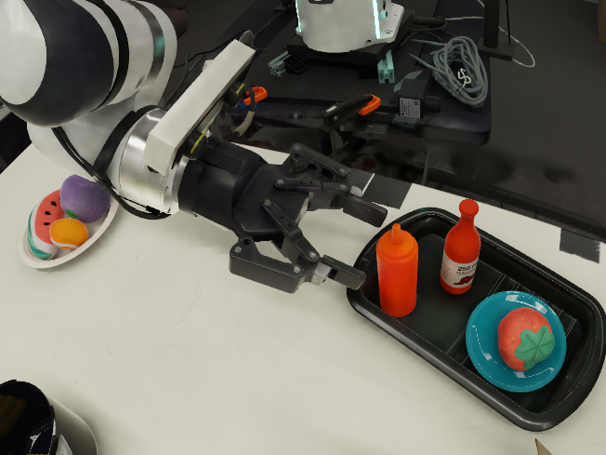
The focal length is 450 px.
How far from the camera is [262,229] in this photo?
14.16 inches

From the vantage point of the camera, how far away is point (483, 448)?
12.75 inches

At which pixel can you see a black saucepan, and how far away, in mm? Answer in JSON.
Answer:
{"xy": [21, 417], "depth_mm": 366}

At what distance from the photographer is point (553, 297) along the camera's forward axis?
391 millimetres

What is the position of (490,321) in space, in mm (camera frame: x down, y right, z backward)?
(83, 177, -390)

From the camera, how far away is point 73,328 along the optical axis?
473mm

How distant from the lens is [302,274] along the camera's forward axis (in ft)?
1.109

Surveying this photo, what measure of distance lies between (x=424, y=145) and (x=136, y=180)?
1.258 meters

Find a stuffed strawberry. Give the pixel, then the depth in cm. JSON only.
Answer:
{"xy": [518, 349], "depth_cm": 33.3}

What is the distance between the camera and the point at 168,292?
0.486m

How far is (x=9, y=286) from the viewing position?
54.2cm

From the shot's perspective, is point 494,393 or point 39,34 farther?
point 494,393

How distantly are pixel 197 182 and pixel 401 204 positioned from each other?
0.257 metres

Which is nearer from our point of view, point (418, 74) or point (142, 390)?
point (142, 390)

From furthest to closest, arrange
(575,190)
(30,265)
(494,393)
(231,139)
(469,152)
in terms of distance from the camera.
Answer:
(469,152)
(575,190)
(231,139)
(30,265)
(494,393)

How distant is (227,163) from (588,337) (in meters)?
0.356

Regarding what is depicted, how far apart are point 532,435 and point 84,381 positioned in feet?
1.472

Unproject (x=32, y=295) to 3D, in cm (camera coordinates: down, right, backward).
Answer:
(8.6, -36.4, -52.1)

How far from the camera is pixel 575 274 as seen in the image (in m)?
0.417
